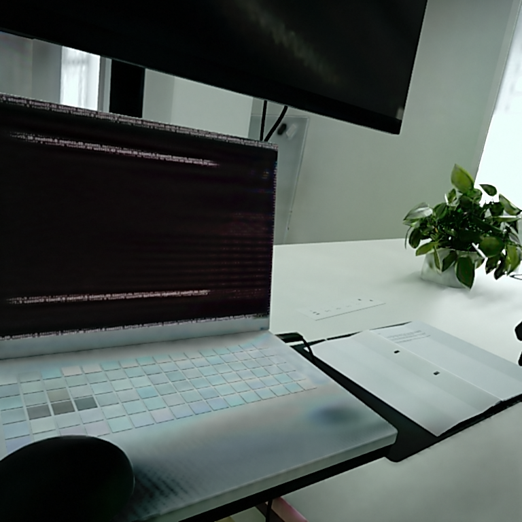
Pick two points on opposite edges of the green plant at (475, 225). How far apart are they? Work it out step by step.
Actual size ≈ 41.2 cm
Edges: (424, 279), (504, 196)
Apparent size = sqrt((504 - 424)^2 + (279 - 196)^2) = 115 px
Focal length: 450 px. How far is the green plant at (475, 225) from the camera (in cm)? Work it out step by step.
Distance from the camera = focal length * actual size / apparent size = 450 * 41.2 / 115 = 161.2 cm
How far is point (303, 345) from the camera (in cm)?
89.3
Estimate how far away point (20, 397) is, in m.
0.38
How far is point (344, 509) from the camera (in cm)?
49.7
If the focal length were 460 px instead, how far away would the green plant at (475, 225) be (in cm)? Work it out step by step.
Distance from the camera = focal length * actual size / apparent size = 460 * 41.2 / 115 = 164.8 cm
